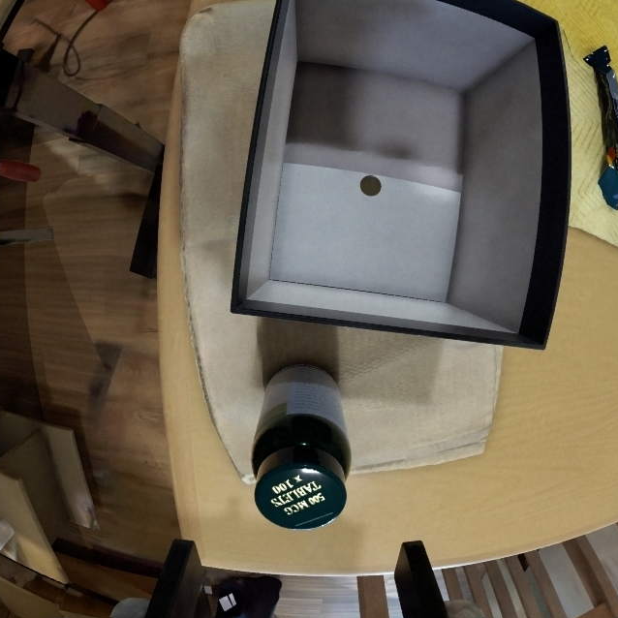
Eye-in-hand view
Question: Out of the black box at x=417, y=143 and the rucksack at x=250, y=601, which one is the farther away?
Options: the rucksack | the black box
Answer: the rucksack

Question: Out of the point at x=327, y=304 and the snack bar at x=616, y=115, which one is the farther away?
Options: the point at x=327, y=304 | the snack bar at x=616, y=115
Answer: the snack bar at x=616, y=115

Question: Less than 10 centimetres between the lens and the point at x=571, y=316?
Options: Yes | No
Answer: No

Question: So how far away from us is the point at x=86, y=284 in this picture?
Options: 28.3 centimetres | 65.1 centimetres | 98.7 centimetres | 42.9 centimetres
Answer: 98.7 centimetres

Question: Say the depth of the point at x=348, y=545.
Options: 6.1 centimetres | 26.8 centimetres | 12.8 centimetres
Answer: 26.8 centimetres

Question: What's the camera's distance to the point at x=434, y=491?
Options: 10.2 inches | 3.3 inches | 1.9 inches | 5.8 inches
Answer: 10.2 inches

